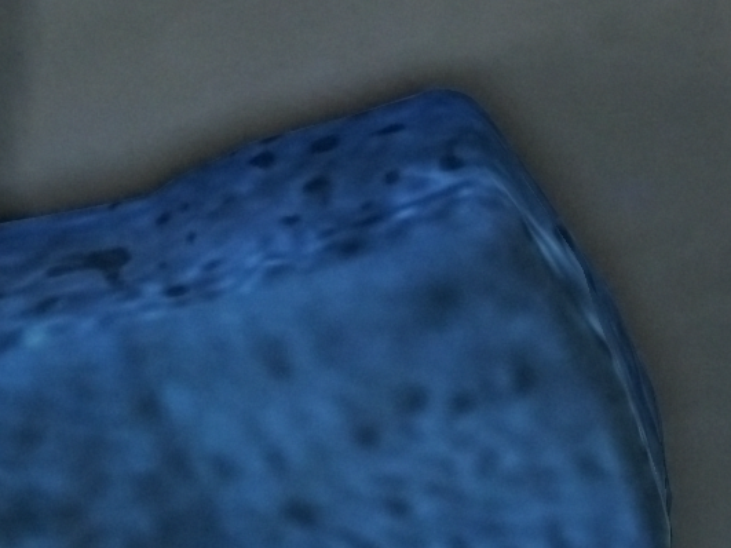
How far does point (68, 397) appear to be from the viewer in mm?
92

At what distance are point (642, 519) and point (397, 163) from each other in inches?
1.15

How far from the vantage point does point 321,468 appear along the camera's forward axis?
0.096 metres

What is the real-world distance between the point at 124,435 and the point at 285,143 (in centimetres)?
2.3

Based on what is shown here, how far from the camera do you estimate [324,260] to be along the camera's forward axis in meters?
0.090

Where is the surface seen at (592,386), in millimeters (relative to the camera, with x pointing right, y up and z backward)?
(15, -7, -92)

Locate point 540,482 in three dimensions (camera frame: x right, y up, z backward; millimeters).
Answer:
(12, -14, -95)

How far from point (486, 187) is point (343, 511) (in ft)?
0.083

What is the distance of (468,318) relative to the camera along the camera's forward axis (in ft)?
0.293

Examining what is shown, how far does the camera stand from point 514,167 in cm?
9.6

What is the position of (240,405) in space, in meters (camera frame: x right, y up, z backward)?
(-0.008, -0.009, -0.093)

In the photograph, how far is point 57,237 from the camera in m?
0.099

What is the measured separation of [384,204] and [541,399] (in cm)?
1.6

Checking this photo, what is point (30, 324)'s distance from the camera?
0.299 feet

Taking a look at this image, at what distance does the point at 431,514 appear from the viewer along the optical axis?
0.098m

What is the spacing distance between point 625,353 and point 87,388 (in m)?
0.038

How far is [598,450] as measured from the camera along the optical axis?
9.3 cm
